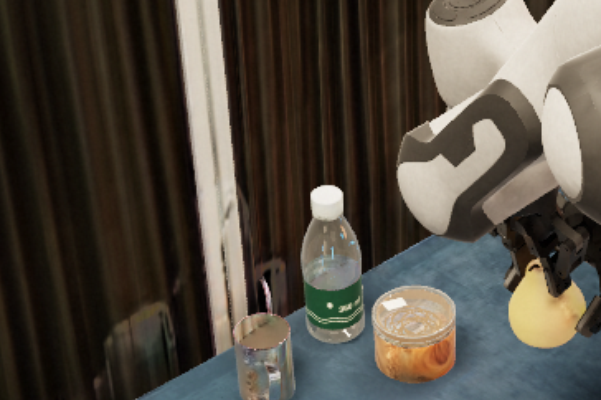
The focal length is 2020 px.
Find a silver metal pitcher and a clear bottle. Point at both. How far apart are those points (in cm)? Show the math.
Silver metal pitcher: at (258, 382), depth ≈ 198.8 cm
Clear bottle: at (339, 291), depth ≈ 203.4 cm
Offset in the image plane ≈ 12.1 cm
Depth offset = 203.4 - 198.8 = 4.6 cm
Straight-line distance = √(offset in the image plane² + depth offset²) = √(12.1² + 4.6²) = 12.9 cm
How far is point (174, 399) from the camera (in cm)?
202.7
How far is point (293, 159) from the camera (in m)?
2.225
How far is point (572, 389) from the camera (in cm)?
200.6
